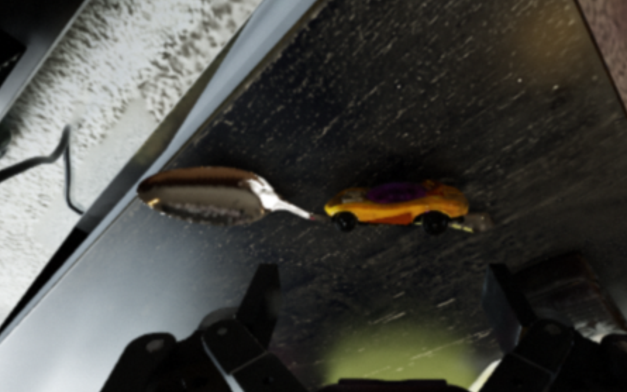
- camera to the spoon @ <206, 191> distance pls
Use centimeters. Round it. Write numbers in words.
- Twenty-three centimetres.
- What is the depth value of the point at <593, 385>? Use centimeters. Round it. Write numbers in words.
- Ten centimetres.
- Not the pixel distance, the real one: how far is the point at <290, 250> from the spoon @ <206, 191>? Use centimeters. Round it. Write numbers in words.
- Seven centimetres.
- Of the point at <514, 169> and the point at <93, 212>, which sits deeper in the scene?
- The point at <93, 212>.
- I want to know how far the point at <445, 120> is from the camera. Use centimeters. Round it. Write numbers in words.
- Eighteen centimetres.
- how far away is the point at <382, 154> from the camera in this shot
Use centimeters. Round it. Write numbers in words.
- Twenty centimetres.
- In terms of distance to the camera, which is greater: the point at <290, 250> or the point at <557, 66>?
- The point at <290, 250>.
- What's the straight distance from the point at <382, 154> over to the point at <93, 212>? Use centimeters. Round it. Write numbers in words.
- Seventy-one centimetres.
